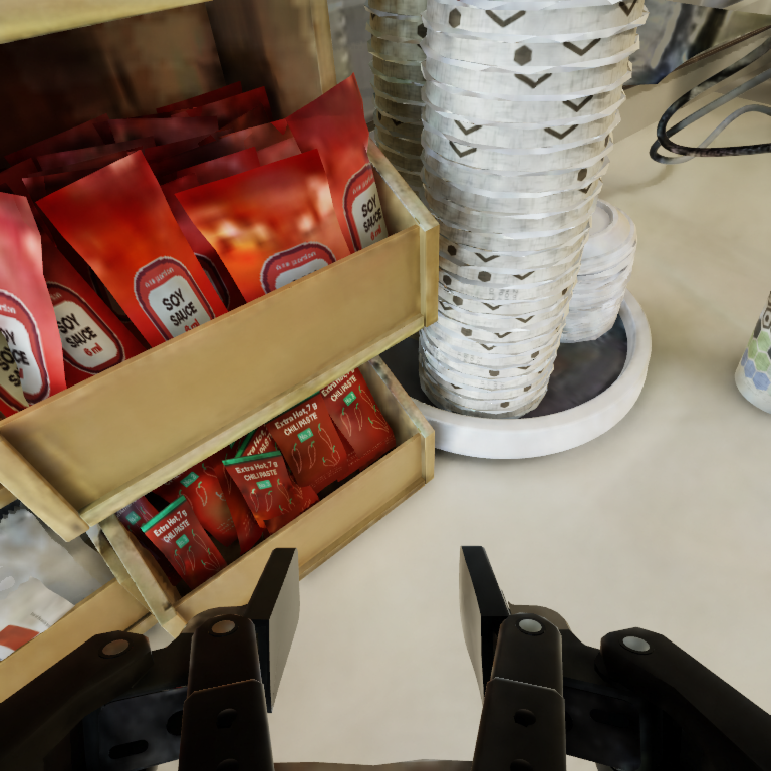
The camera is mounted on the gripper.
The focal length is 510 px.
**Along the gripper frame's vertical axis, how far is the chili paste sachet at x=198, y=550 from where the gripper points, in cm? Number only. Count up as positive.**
-3.3

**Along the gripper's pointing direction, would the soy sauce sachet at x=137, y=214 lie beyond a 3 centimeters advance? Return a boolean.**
false

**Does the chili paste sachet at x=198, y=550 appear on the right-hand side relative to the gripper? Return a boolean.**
false

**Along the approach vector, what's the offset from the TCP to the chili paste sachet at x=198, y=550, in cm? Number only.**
8.7

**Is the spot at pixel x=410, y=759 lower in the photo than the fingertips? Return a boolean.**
true

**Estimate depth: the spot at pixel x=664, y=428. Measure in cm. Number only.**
34.8

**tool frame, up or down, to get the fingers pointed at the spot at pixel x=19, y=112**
up

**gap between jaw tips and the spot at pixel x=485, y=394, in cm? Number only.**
18.0

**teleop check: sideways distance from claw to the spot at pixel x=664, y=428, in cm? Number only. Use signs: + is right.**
+19.1

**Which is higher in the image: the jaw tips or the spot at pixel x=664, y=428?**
the spot at pixel x=664, y=428

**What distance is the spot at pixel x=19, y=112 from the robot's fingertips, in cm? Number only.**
23.9

